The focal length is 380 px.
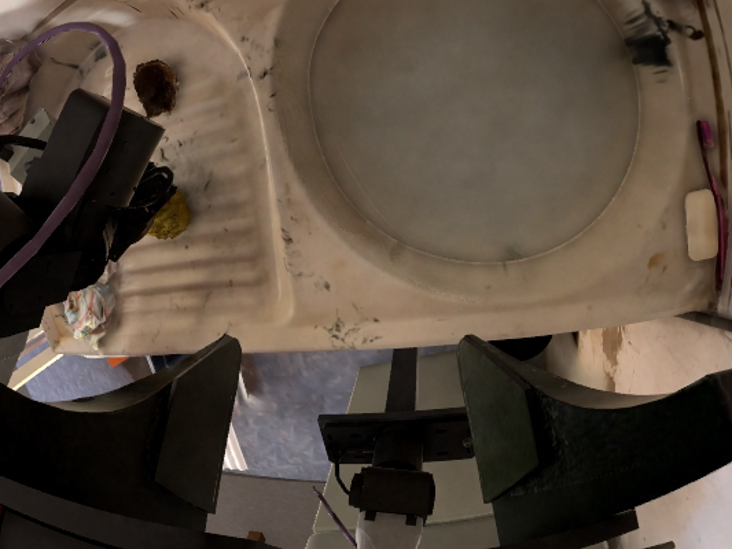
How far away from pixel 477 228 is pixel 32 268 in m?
0.431

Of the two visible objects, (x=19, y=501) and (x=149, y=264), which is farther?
(x=149, y=264)

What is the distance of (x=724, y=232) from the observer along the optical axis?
30.6 centimetres

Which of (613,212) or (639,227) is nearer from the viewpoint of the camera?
(639,227)

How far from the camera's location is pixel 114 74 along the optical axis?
0.436 ft

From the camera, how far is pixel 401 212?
45.3 cm

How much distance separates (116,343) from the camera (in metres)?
0.505

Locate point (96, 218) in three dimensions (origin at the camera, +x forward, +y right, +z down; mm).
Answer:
(195, -165, -36)

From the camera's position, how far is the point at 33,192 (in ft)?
0.541

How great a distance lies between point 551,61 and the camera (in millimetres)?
369

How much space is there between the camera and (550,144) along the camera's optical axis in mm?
403

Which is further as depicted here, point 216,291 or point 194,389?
point 216,291

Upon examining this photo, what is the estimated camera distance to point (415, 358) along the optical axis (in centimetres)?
62.6

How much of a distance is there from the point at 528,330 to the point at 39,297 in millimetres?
433

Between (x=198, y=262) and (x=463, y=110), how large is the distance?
379mm

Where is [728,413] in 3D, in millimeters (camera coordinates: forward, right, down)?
(31, 46, 17)

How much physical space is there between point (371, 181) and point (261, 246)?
154 mm
